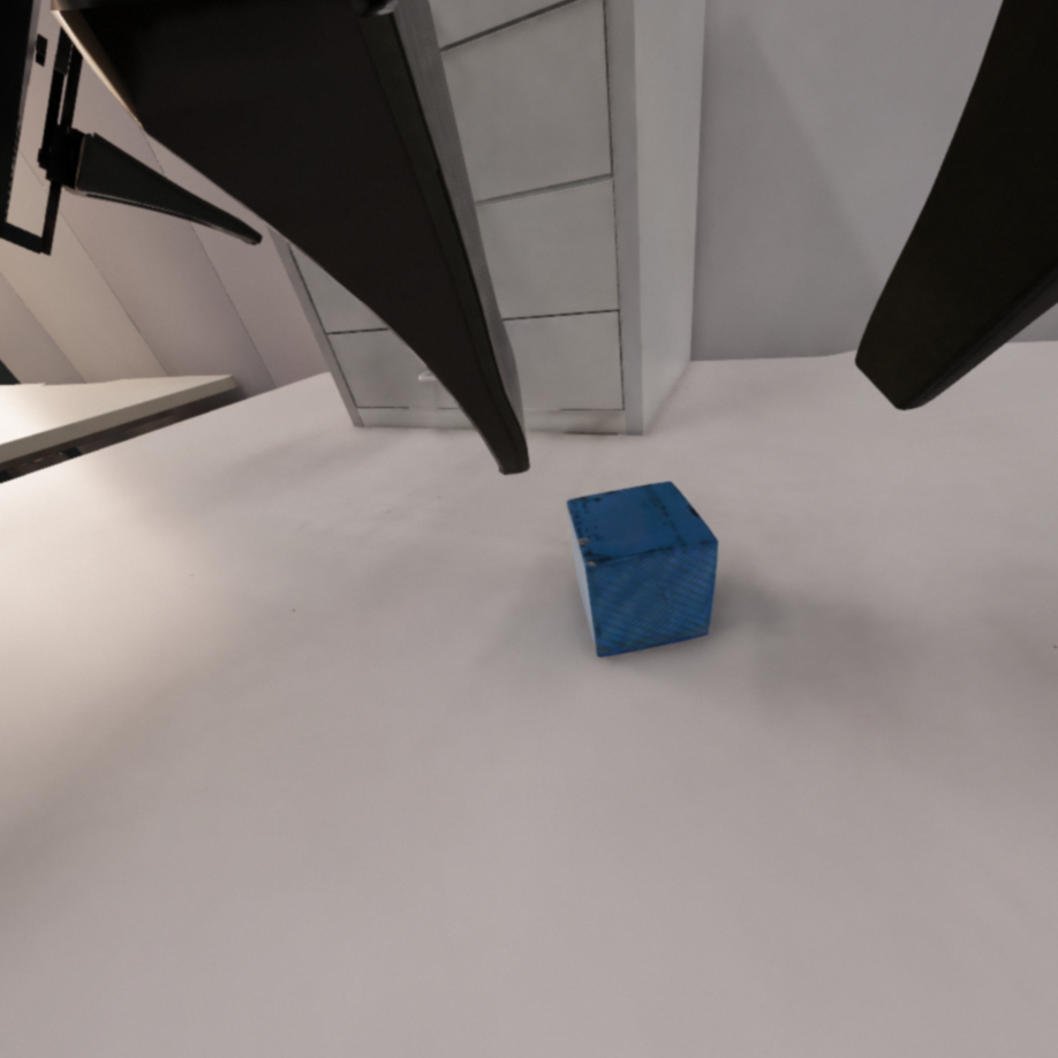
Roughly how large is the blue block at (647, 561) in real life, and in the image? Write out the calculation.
Real span ≈ 6.9 cm
Edges: (633, 487), (663, 645)
Apparent span = √((663 - 633)² + (645 - 487)²) = 161 px
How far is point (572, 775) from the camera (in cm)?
13.6
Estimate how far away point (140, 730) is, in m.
0.171
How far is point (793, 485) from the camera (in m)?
0.264
